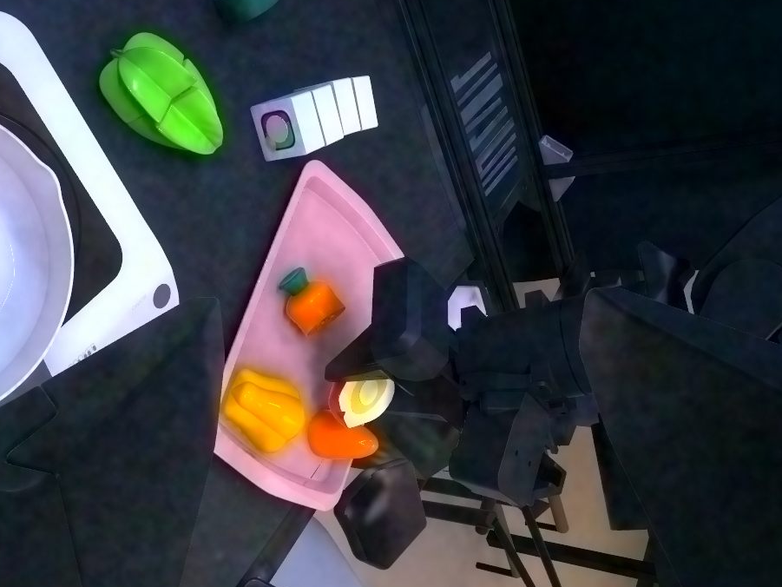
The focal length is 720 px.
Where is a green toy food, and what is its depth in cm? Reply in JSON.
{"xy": [138, 75], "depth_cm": 36.4}
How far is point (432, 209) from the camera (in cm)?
66.0
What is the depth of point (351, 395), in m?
0.48
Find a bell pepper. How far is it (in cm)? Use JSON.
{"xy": [277, 412], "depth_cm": 45.6}
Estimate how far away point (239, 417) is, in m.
0.45
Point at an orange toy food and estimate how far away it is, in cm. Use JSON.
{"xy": [322, 304], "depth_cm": 47.6}
